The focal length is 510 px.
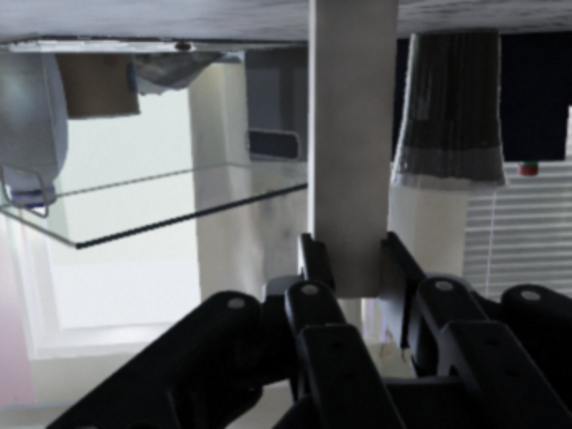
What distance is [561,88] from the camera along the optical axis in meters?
0.473

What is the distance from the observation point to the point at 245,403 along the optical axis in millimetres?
121

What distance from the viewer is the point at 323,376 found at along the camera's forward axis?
0.089 m

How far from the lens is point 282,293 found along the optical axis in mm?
135

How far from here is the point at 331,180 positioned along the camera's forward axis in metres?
0.156

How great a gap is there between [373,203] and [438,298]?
0.144 feet

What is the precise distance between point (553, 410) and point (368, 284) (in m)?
0.085

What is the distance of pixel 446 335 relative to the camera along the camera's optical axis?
0.107 meters

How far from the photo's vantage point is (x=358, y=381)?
3.46 inches

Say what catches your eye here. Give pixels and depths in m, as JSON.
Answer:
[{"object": "plastic cup", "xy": [435, 114], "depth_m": 0.392}, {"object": "clear plastic bin", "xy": [80, 127], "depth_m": 0.290}, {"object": "off-white rectangular block", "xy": [363, 146], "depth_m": 0.154}]

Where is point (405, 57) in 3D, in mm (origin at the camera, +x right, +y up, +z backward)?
(113, 150, -488)

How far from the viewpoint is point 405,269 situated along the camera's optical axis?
0.142 meters

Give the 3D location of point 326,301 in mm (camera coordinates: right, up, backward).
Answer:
(9, -21, -121)
